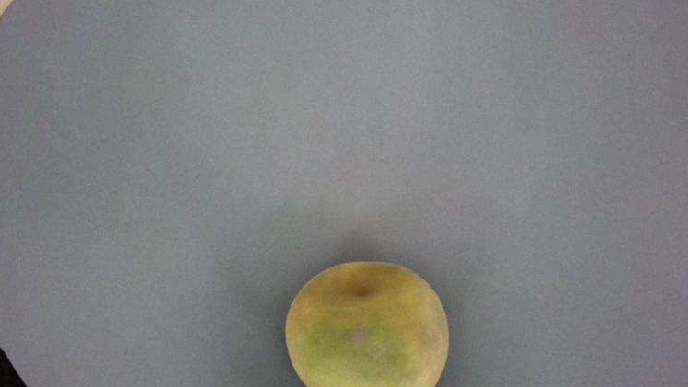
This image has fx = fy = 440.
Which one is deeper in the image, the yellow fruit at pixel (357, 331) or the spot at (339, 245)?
The spot at (339, 245)

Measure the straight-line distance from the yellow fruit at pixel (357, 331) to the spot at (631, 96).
18.8 centimeters

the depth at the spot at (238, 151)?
24.0 centimeters

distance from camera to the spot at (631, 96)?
23.1 centimeters

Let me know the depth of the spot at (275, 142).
23.9 centimeters

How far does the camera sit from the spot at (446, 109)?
23.5 centimeters

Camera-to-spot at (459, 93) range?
23.5 centimeters

